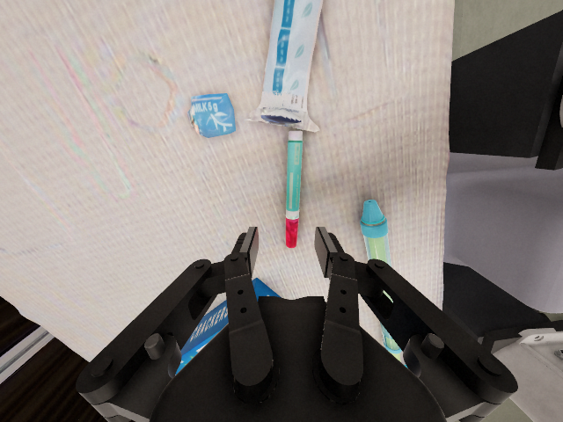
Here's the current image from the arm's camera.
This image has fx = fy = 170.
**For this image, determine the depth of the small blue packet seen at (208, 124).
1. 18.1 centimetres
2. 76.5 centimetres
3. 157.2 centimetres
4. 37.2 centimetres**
1

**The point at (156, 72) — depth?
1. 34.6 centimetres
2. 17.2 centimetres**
2

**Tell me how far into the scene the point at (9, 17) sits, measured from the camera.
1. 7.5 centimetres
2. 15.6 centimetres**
2

